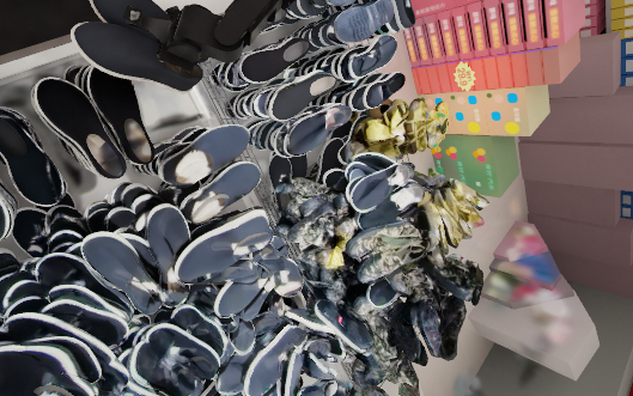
Input: I need to know which is nearer the camera, the spot at (140,294) or the spot at (409,302).
Output: the spot at (140,294)
Input: Depth of the upturned slipper located at (367,18) from the viewer (centimetres)?
Output: 109.7 cm
Input: Give me the difference in range between the spot at (336,254) and the spot at (35,148), the first being farther. Give it in centimetres.
Output: 61.6 cm
Input: What's the range from the camera to the spot at (7,13) (centimetres)?
Output: 112.6 cm
Input: Estimate how far from the lens the spot at (390,250) is. Give it in centimetres.
Output: 123.8 cm
